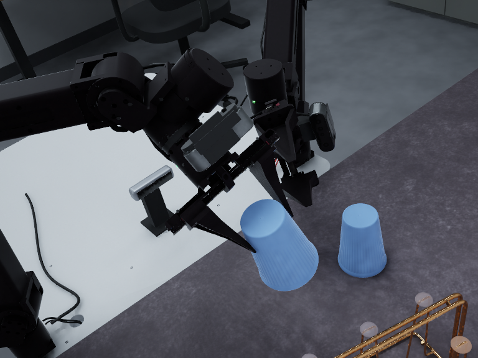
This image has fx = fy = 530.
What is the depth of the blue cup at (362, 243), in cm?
88.1
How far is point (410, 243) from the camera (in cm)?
90.0
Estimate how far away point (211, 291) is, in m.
0.896
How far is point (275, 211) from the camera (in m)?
0.609
